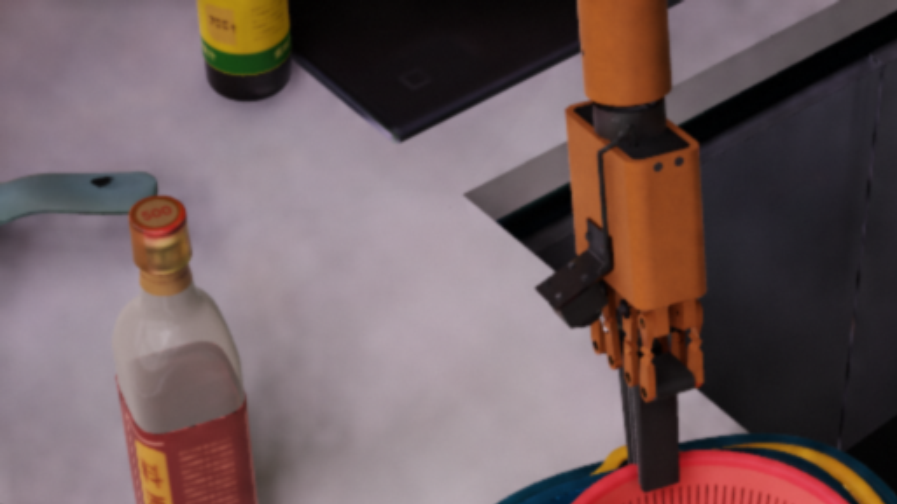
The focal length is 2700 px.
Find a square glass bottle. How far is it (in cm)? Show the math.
Pixel: (203, 424)
Opposite edges: (124, 432), (247, 412)
Size in the image = √((247 - 124)² + (432 - 412)²) = 125 px
True size ≈ 7.2 cm
Distance = focal length × true size / size in the image = 2700 × 7.2 / 125 = 155.5 cm
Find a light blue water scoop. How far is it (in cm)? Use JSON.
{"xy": [72, 186], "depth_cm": 161.8}
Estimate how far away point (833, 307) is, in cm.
218.7
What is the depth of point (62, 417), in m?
1.63
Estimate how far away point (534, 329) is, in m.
1.70
